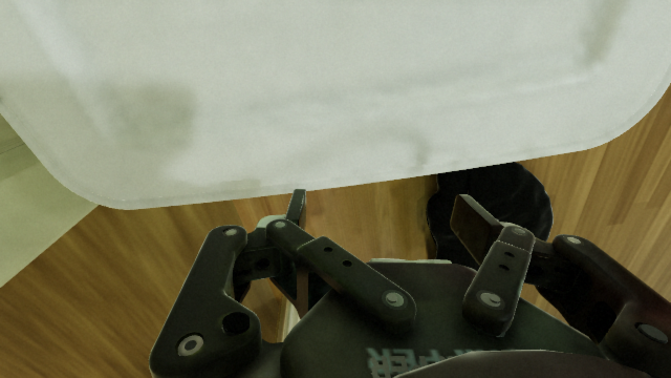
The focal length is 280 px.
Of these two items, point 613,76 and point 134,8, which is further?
point 613,76

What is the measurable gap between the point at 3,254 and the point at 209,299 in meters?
0.25

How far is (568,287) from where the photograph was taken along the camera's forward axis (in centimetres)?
11.2

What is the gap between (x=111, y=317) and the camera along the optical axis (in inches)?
46.60

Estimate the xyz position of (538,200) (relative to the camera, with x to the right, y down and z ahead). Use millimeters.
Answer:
(642, 35, 875)

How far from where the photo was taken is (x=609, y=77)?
166 millimetres

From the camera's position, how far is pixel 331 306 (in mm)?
78

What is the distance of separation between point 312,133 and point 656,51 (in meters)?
0.20

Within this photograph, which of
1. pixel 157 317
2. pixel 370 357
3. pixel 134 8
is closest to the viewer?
pixel 370 357

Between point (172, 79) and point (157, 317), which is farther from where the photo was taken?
point (157, 317)

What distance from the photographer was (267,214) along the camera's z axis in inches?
36.81

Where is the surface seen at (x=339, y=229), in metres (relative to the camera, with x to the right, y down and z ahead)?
(0.013, 0.143, 0.981)

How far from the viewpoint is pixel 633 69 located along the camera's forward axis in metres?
0.16

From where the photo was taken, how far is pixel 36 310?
44.84 inches

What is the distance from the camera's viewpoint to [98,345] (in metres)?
1.29

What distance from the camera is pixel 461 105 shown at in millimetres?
171

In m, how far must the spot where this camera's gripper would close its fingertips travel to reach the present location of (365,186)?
0.72

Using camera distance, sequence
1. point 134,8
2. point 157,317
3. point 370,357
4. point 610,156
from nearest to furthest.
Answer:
point 370,357
point 134,8
point 610,156
point 157,317

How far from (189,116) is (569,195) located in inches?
46.58

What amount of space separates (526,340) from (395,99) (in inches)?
5.44

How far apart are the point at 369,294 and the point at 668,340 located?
0.08m

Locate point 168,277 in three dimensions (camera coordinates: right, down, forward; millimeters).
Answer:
(-648, 343, 1072)

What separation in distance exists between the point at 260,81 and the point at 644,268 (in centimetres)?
171.4

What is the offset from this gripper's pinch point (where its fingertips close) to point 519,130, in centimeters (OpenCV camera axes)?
(9.5, -4.3, 0.9)

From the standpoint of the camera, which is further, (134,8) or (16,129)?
(16,129)

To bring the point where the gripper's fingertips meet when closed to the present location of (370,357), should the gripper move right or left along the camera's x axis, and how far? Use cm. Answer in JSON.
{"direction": "left", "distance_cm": 1.8}

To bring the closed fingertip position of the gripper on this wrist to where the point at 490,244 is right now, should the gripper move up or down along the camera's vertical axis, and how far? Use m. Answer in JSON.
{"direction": "down", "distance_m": 0.020}
